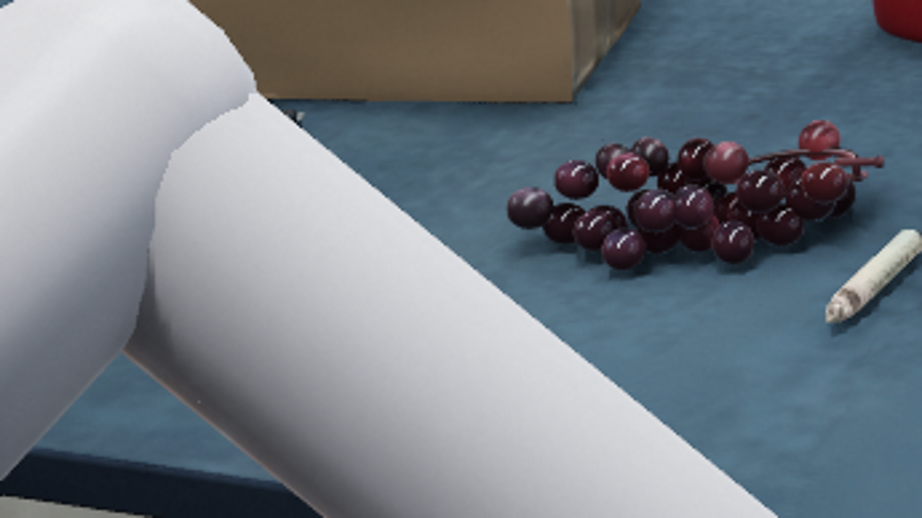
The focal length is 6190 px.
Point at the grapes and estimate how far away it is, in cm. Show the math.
Location: (658, 220)
Edge pixels: (507, 217), (854, 184)
Size in the image = √((854 - 507)² + (217 - 184)²) = 349 px
Actual size ≈ 16.3 cm
Distance from the camera = focal length · actual size / size in the image = 6190 · 16.3 / 349 = 289.1 cm
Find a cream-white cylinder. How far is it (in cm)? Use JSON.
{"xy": [840, 305], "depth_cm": 275.7}
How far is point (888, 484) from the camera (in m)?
2.61
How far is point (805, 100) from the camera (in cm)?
301.8
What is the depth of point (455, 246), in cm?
288.1
